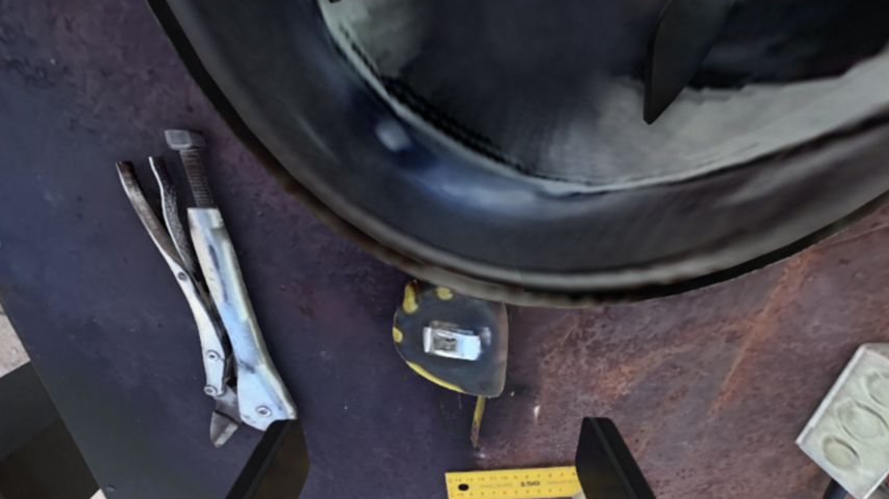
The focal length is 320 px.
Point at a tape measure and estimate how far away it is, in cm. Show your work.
Location: (437, 319)
Edges: (396, 349), (504, 379)
Size in pixels = sqrt((504 - 396)^2 + (379 - 349)^2) = 112 px
Actual size ≈ 6.8 cm
Depth = focal length * actual size / size in pixels = 320 * 6.8 / 112 = 19.4 cm
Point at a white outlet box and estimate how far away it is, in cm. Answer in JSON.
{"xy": [881, 445], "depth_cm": 21.6}
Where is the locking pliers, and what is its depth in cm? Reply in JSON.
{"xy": [214, 280], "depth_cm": 18.8}
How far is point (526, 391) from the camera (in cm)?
24.5
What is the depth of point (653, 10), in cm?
14.1
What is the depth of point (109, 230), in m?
0.191
